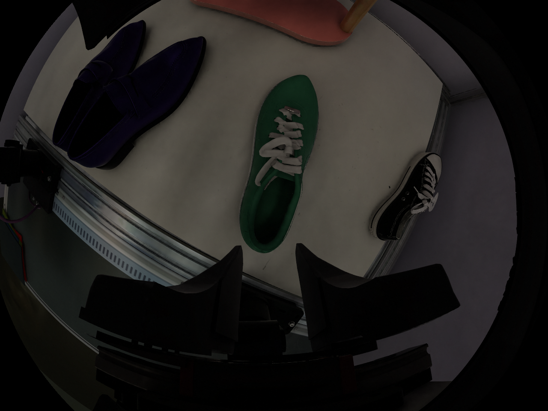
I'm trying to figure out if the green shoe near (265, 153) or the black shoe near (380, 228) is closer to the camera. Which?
the green shoe
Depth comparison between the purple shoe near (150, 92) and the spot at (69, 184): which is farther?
the spot at (69, 184)
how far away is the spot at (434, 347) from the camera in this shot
21.5 cm
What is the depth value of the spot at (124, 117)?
20.9 cm
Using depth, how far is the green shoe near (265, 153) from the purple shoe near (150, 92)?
21.0 cm
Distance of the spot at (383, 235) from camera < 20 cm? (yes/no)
no
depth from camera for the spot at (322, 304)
7.2 cm
